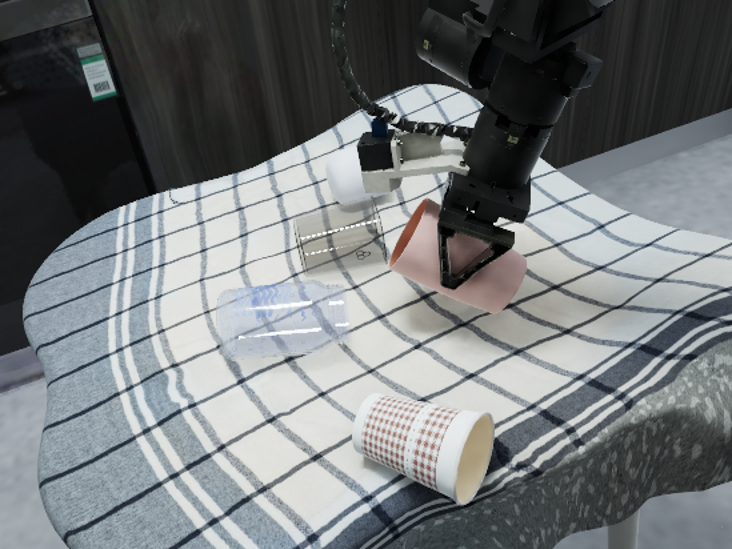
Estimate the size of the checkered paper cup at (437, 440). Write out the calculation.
Physical span ≈ 11.0 cm
Edges: (362, 403), (487, 465)
Apparent span = √((487 − 362)² + (465 − 403)²) = 140 px
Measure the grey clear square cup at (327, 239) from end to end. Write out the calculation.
Physical span ≈ 9.1 cm
Edges: (297, 246), (382, 229)
Apparent span = √((382 − 297)² + (246 − 229)²) = 87 px
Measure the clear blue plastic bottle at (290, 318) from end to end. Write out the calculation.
Physical span ≈ 12.2 cm
Edges: (217, 326), (347, 313)
Apparent span = √((347 − 217)² + (326 − 313)²) = 131 px
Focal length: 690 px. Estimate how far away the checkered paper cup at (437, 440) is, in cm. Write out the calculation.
Depth = focal length × physical span ÷ apparent span = 690 × 11.0 ÷ 140 = 54.2 cm
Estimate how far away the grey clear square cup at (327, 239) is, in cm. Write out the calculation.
Depth = focal length × physical span ÷ apparent span = 690 × 9.1 ÷ 87 = 72.2 cm
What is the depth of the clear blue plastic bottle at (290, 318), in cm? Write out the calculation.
Depth = focal length × physical span ÷ apparent span = 690 × 12.2 ÷ 131 = 64.3 cm
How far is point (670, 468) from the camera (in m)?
0.618
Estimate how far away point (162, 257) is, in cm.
85.0
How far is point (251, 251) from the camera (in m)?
0.832
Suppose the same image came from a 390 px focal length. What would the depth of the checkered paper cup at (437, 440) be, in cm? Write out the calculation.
Depth = focal length × physical span ÷ apparent span = 390 × 11.0 ÷ 140 = 30.6 cm
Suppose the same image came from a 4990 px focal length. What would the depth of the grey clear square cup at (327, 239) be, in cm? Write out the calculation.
Depth = focal length × physical span ÷ apparent span = 4990 × 9.1 ÷ 87 = 521.9 cm
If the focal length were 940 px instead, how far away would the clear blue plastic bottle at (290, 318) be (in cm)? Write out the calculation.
Depth = focal length × physical span ÷ apparent span = 940 × 12.2 ÷ 131 = 87.5 cm
